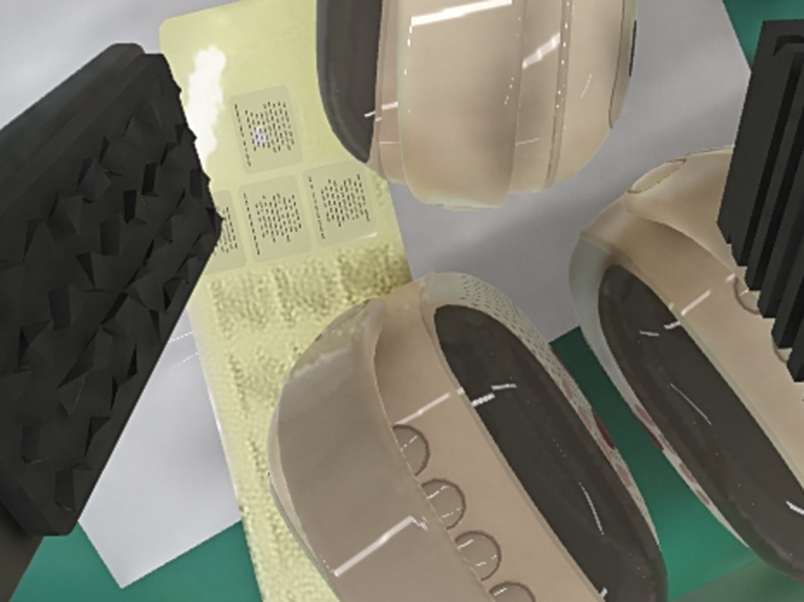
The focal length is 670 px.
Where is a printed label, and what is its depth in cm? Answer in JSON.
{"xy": [279, 201], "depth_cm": 22.2}
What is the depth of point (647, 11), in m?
0.220
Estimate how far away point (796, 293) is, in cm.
5.8
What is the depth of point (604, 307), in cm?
15.3
